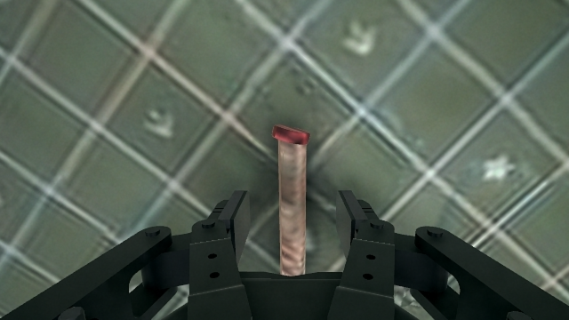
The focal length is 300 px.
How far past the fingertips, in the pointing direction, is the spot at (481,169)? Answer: The approach depth from the fingertips to the spot at (481,169) is about 14 millimeters.
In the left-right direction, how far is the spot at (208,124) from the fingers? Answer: Relative to the jaws, the side-to-side position of the spot at (208,124) is 44 millimeters to the left.
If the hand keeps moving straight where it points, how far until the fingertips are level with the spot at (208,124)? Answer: The gripper's remaining advance to be level with the spot at (208,124) is 13 millimeters.
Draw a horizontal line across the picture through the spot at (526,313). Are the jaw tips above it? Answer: Yes.
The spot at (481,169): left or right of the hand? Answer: To bring the tool in line with the spot at (481,169), nudge it right.
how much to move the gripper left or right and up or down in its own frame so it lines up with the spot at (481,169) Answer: To line the gripper up with the spot at (481,169) in its own frame, it should move 99 millimeters to the right and 19 millimeters up.
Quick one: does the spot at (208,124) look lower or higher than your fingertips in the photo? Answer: The spot at (208,124) is higher in the photo.
